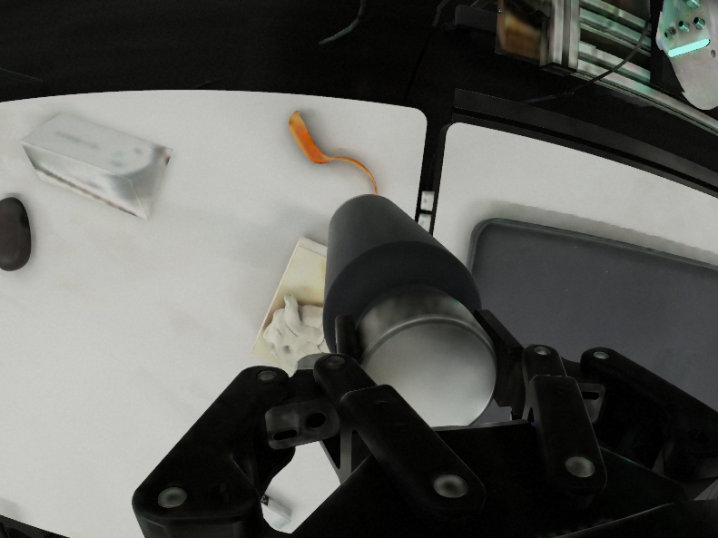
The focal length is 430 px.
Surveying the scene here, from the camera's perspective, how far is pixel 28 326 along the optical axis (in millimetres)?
480

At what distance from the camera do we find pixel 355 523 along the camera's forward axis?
0.210 ft

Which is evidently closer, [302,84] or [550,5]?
[550,5]

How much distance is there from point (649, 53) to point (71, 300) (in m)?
0.89

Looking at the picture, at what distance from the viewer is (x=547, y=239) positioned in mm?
507

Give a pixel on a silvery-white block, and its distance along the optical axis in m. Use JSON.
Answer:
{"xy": [124, 184], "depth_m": 0.424}

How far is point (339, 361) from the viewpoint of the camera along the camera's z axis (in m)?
0.12

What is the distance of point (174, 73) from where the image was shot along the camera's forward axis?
1041mm

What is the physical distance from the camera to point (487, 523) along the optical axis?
0.06 metres

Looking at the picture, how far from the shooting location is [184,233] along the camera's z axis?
0.48 metres

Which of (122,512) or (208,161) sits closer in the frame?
(208,161)

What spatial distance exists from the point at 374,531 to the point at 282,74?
117.8 centimetres

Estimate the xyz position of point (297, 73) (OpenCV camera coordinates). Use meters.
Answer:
(-0.158, -0.528, 1.078)

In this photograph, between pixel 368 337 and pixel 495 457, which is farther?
pixel 368 337

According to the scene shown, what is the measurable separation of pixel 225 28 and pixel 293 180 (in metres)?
0.84

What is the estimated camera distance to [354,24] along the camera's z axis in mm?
1005

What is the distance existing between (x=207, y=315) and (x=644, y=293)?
60.2cm

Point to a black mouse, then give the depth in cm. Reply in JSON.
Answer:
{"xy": [5, 253], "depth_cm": 42.3}

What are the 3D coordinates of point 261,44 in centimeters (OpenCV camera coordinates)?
(-25.1, -61.3, 104.9)
